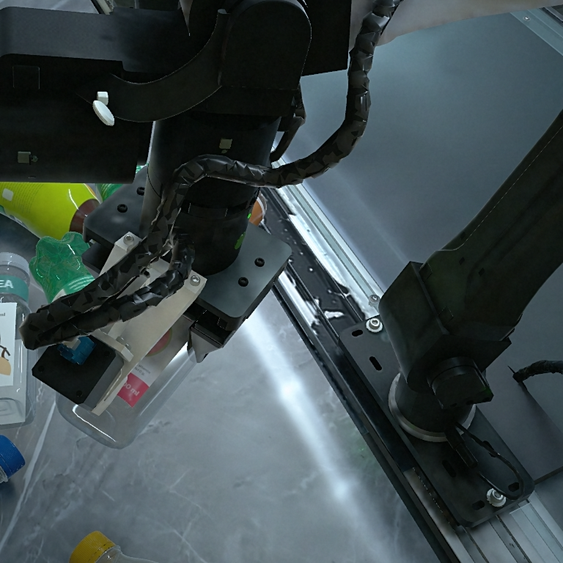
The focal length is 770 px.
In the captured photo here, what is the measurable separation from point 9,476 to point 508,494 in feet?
1.218

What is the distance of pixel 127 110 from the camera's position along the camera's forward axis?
0.307 metres

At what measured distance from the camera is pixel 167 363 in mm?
443

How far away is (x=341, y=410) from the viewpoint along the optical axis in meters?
0.662

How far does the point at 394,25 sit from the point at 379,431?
408 millimetres

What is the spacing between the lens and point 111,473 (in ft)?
2.001

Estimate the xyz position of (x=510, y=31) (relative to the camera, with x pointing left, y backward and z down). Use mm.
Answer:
(-320, -1074, -349)

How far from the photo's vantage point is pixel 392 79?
3.217ft

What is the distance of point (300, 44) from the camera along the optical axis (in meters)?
0.290

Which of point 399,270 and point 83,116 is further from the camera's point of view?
point 399,270

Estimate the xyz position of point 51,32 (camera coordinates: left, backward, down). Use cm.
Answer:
(9.3, -31.3, -10.1)

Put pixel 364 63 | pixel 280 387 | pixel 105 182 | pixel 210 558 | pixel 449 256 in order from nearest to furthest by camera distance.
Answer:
pixel 364 63 < pixel 105 182 < pixel 449 256 < pixel 210 558 < pixel 280 387

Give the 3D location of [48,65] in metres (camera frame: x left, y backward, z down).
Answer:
(0.092, -0.305, -0.085)

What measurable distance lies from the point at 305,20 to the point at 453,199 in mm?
587

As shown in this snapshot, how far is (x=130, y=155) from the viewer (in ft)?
1.094

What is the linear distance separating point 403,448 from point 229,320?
29.7 centimetres

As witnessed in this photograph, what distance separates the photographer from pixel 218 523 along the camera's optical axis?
590 mm

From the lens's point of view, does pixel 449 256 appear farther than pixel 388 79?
No

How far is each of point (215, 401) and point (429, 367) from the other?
0.208 metres

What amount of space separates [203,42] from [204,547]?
405 millimetres

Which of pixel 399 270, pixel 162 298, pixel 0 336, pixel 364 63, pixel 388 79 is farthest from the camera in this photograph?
pixel 388 79

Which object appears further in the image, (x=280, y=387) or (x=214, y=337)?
(x=280, y=387)

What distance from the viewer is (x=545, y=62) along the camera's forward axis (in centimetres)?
102.9
